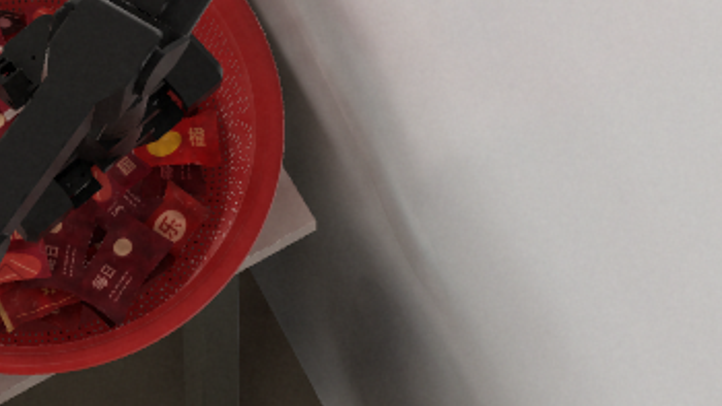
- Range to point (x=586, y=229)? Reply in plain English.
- Roughly 3.84 m from the viewpoint.
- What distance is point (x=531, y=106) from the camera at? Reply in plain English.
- 3.81 m.
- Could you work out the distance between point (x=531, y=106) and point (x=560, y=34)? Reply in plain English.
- Approximately 0.19 m.
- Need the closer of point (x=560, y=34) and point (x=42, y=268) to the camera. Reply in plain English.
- Point (x=560, y=34) is in front.
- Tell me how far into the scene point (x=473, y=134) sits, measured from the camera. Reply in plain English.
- I'd say 4.02 m.
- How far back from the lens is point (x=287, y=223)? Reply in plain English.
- Roughly 4.52 m.
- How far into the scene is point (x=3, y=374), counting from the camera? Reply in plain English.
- Its depth is about 4.49 m.
